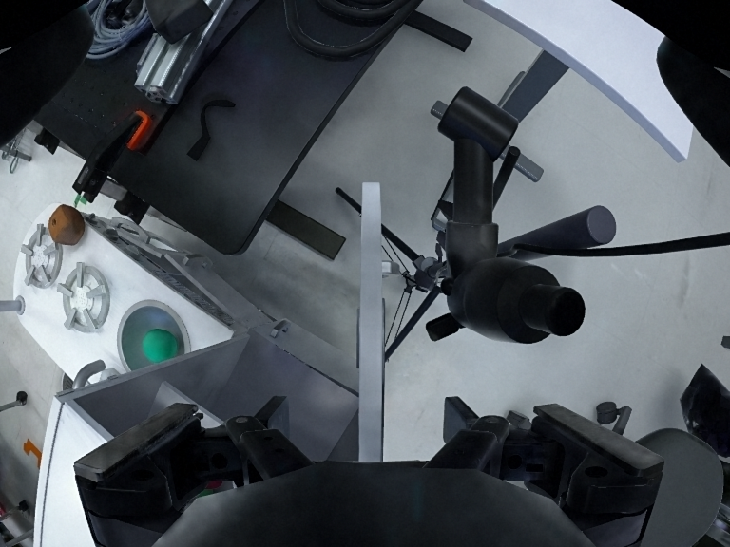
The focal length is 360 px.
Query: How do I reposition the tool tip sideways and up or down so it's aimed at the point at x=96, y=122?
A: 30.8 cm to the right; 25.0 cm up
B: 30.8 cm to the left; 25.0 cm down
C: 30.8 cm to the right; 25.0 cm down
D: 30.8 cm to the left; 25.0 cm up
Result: D
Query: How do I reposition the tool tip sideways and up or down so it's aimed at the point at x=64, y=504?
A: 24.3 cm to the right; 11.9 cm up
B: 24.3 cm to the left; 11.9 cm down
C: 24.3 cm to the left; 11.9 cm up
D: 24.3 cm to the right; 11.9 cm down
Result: B
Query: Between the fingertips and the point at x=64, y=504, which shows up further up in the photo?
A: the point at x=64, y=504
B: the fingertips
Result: B
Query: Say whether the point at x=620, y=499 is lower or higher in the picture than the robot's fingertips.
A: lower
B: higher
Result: A
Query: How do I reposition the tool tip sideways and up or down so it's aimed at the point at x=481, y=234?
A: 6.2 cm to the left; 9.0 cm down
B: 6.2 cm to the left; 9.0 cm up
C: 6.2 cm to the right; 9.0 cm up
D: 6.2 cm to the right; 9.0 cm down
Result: C
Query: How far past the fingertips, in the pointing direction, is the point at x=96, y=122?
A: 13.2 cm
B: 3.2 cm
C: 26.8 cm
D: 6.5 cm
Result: A
